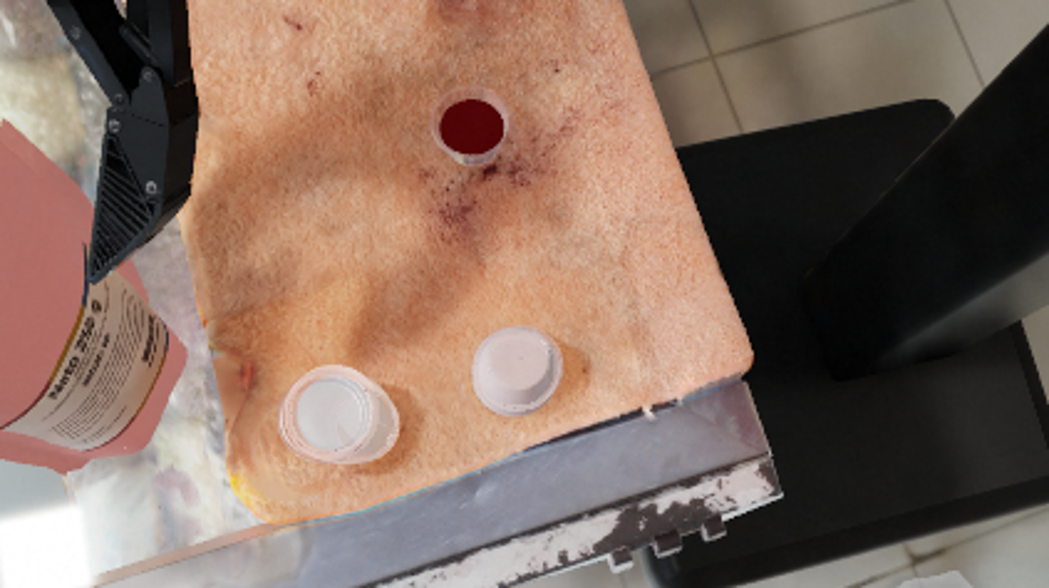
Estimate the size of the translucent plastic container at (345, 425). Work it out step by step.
Physical span ≈ 4.7 cm
Edges: (324, 369), (324, 463)
Span in the image = 463 - 369 = 94 px
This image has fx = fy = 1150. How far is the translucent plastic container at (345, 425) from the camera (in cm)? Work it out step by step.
Distance = focal length * physical span / span in the image = 1150 * 4.7 / 94 = 57.5 cm
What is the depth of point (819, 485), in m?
1.433
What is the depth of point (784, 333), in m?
1.471
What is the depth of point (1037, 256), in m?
0.925
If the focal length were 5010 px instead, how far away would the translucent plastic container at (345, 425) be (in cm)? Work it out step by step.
Distance = focal length * physical span / span in the image = 5010 * 4.7 / 94 = 250.5 cm
